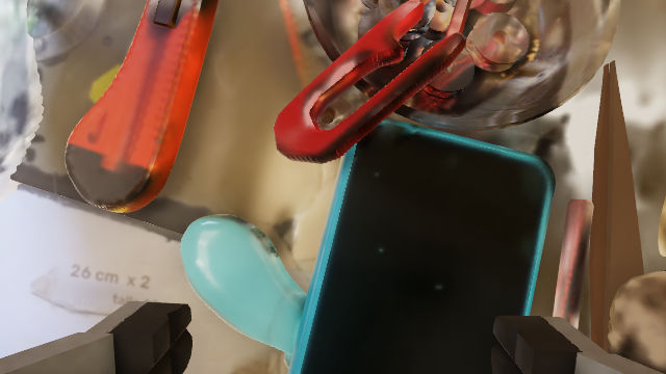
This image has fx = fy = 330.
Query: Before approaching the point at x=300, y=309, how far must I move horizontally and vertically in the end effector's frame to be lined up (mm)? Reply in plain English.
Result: The in-plane displacement from the gripper axis to the point at x=300, y=309 amounts to 16 mm to the left and 15 mm down.
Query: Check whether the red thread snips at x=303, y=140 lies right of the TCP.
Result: No.
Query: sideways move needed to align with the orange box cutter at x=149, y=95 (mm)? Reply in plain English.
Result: The lateral offset of the orange box cutter at x=149, y=95 from the gripper fingertips is 78 mm to the left.
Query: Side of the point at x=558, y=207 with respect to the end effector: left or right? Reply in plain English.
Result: The lateral correction needed for the point at x=558, y=207 is to the right.
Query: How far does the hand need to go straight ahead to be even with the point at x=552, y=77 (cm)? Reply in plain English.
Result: The axial distance from the jaws to the point at x=552, y=77 is 4.7 cm.
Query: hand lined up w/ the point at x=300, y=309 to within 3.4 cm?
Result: Yes.
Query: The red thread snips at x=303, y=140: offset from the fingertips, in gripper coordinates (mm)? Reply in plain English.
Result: Measured from the fingertips in the gripper's frame, the red thread snips at x=303, y=140 lies 11 mm to the left, 50 mm up and 17 mm forward.
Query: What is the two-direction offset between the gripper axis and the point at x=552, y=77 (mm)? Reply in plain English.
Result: The sideways and vertical offset from the gripper's axis to the point at x=552, y=77 is 77 mm to the right and 74 mm up.
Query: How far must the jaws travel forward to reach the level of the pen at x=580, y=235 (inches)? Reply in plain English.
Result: Along where the gripper points, the separation between its tips and the pen at x=580, y=235 is 1.8 in.
